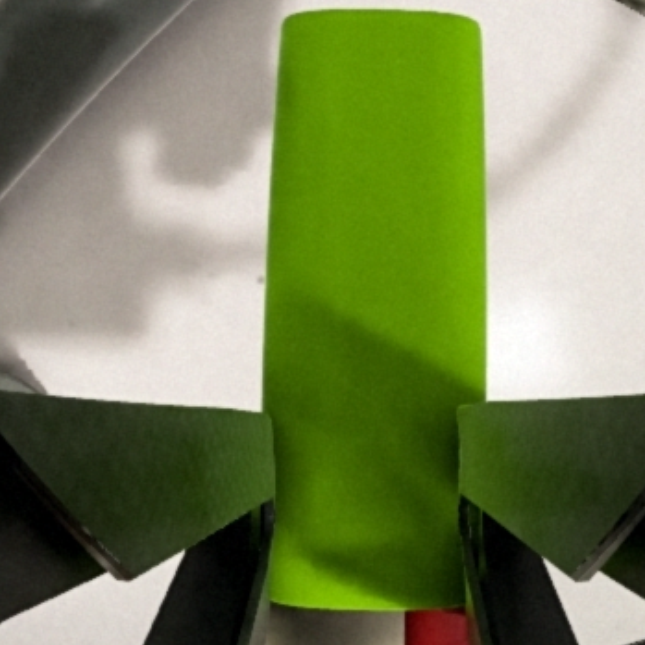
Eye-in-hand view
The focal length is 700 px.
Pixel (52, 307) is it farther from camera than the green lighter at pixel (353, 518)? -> yes
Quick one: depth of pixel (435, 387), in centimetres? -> 7.0 centimetres
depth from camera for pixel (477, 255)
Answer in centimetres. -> 7.1 centimetres
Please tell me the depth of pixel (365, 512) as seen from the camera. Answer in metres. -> 0.069 metres
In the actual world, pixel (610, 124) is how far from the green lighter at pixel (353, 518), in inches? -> 5.4 inches
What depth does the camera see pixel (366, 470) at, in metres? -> 0.069 metres
